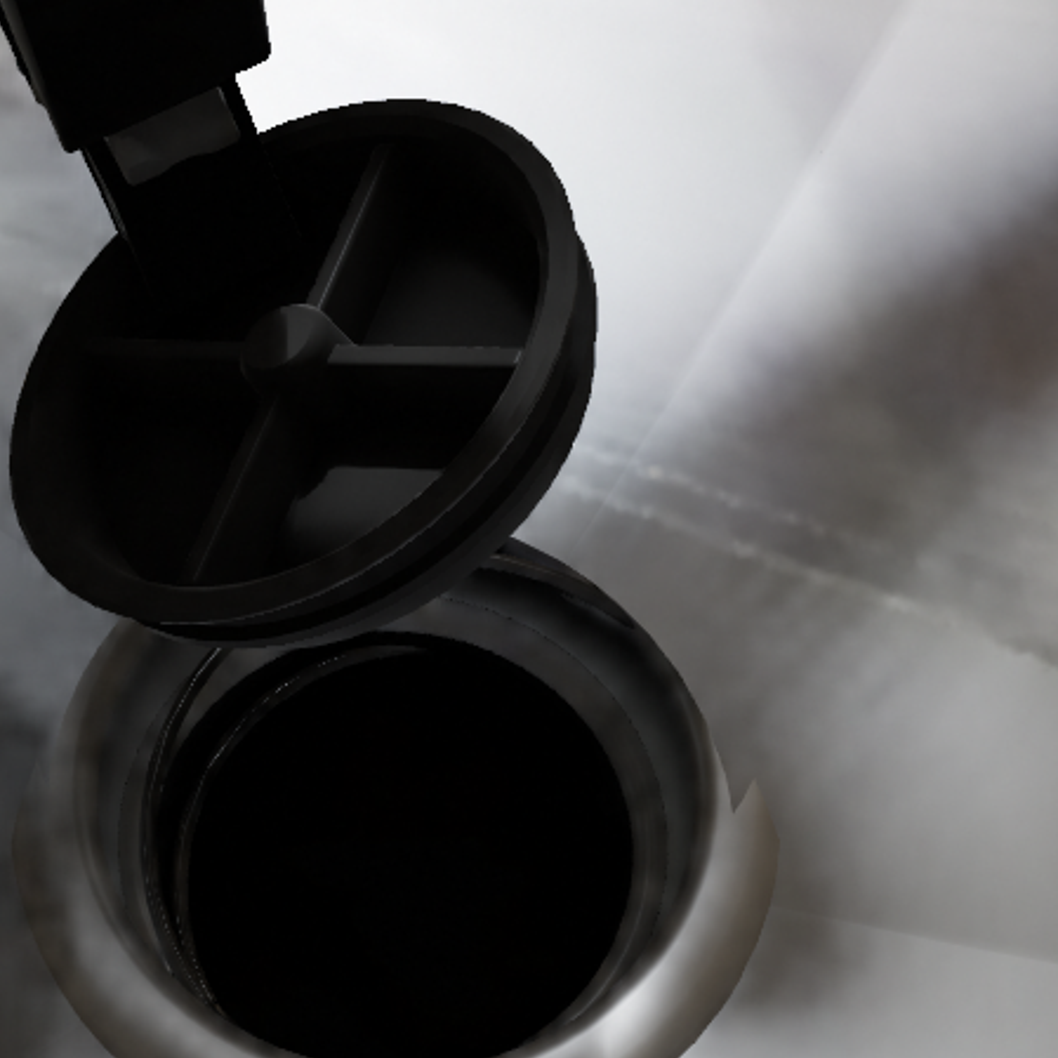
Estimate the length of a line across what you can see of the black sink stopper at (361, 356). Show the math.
Real size ≈ 7.8 cm
Edge pixels: (49, 574), (572, 209)
Apparent size = √((572 − 49)² + (574 − 209)²) = 638 px
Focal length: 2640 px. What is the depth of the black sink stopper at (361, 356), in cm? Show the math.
Depth = focal length × real size / apparent size = 2640 × 7.8 / 638 = 32.3 cm
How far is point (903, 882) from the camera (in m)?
0.39
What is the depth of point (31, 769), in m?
0.39
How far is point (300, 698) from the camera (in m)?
0.45
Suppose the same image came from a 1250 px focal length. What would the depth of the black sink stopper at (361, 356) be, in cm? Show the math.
Depth = focal length × real size / apparent size = 1250 × 7.8 / 638 = 15.3 cm
